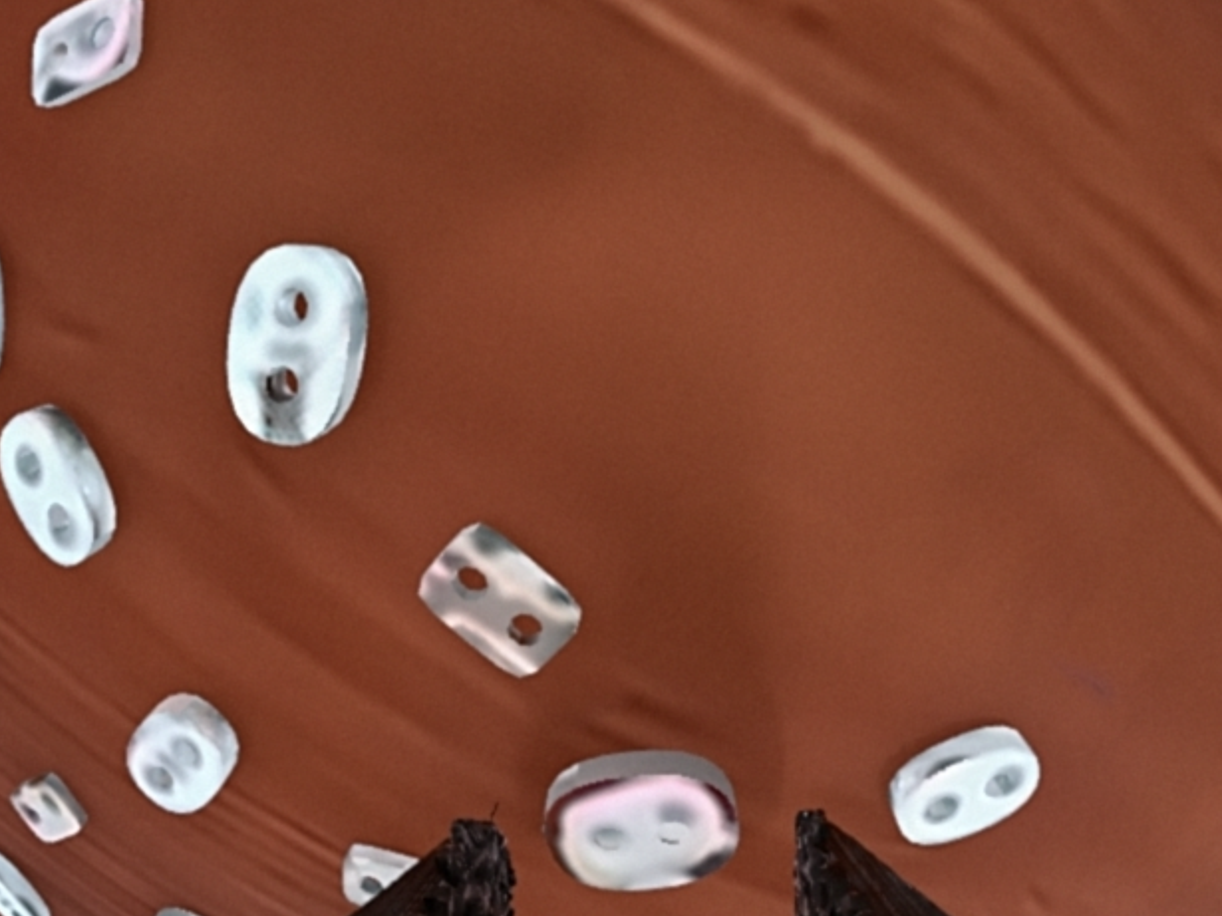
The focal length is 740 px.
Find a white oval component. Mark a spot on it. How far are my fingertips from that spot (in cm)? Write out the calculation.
Where the fingertips would meet: at (648, 858), depth ≈ 9.1 cm
White oval component: at (614, 823), depth ≈ 9.4 cm
Forward = object depth - fingertip depth = 9.4 - 9.1 = 0.3 cm
Right of the fingertips ≈ -0.5 cm
Down from the fingertips ≈ -0.4 cm
Distance = √(forward² + right² + down²) = √(0.3² + (-0.5)² + (-0.4)²) = 0.7 cm
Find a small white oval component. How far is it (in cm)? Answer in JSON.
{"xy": [175, 777], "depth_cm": 8.9}
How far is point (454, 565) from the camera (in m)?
0.083
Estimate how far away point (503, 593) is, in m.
0.084
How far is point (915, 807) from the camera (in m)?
0.097
